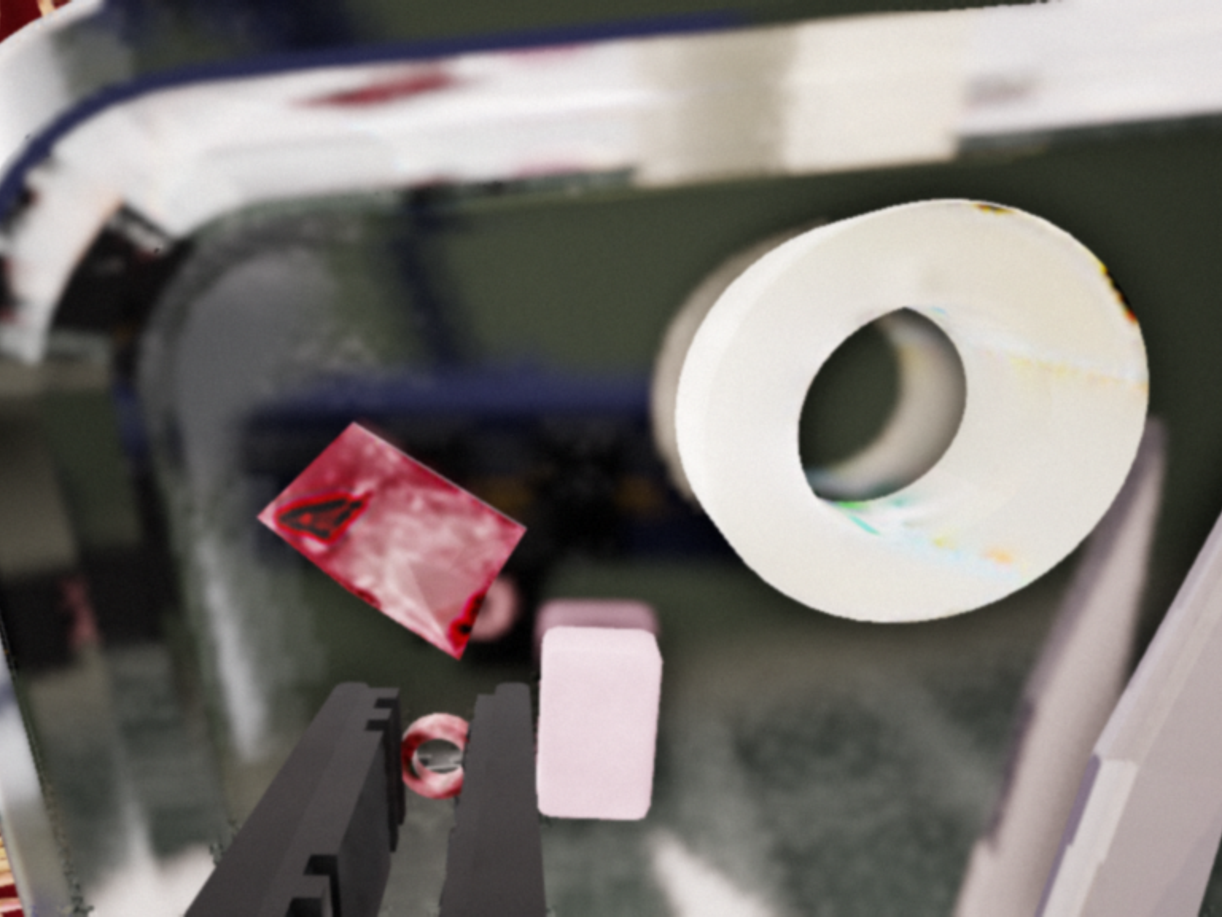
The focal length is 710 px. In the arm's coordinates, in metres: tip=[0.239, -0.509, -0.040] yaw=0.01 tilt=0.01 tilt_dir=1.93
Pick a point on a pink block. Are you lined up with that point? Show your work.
Pink block: at (614, 733)
Spot straight below the gripper: (458, 657)
Offset right in the picture ≈ 0.021 m
Offset up in the picture ≈ -0.007 m
Picture right, in the arm's axes = (cos(yaw), sin(yaw)) = (cos(0.01), sin(0.01)) = (1.000, 0.010)
Picture up, in the arm's axes = (-sin(yaw), cos(yaw)) = (-0.010, 1.000)
Move = offset right · picture right + offset up · picture up = 0.021 · (1.000, 0.010) + (-0.007) · (-0.010, 1.000) = (0.021, -0.007) m
Goal = tip + move = (0.239, -0.509) + (0.021, -0.007) = (0.260, -0.516) m
Distance to move = √(0.021² + (-0.007)²) = 0.022 m
Lined up (within 0.02 m)? 0.022 ≥ 0.02, so no
